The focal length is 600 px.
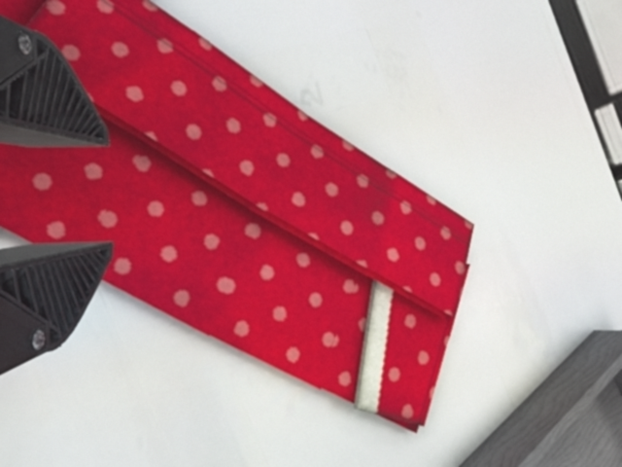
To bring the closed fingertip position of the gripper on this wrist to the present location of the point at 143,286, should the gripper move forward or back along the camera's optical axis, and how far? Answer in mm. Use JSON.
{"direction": "forward", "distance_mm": 126}

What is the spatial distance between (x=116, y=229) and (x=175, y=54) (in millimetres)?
102

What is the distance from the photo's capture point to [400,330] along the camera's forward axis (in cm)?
38.5

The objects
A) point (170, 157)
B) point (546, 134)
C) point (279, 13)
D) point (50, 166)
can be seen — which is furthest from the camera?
point (546, 134)

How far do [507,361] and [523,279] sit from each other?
0.213 feet

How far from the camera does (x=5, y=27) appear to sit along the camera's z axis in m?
0.134

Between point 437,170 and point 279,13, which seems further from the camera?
point 437,170

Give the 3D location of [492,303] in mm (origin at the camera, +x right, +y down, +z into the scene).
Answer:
(135, 52, 444)

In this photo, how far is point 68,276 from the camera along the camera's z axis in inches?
6.43

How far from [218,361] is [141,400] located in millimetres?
46

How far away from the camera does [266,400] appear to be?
35.0 centimetres

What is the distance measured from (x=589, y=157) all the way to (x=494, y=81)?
0.119 m

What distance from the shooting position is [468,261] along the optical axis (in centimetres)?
43.9

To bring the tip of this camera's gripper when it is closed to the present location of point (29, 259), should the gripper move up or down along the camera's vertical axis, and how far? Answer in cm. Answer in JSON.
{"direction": "down", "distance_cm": 1.8}

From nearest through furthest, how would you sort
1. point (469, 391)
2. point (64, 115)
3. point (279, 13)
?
point (64, 115) < point (279, 13) < point (469, 391)

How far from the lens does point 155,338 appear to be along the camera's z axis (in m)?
0.325

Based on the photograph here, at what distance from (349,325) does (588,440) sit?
0.780 ft

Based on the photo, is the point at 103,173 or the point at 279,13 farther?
the point at 279,13

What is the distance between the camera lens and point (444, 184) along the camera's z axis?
0.438 m

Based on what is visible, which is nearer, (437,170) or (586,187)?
(437,170)

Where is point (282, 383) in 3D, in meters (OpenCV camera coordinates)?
(-0.017, 0.090, 0.356)

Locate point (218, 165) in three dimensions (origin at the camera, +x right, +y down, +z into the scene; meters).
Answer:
(-0.052, -0.038, 0.332)

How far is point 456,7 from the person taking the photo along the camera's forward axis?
1.537 ft

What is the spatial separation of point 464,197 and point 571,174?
0.412 ft

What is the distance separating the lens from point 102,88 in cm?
30.7

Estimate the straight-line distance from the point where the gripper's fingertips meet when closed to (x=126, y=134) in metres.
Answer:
0.141

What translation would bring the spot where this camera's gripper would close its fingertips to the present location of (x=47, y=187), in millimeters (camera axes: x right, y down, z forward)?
(-58, -11, 110)
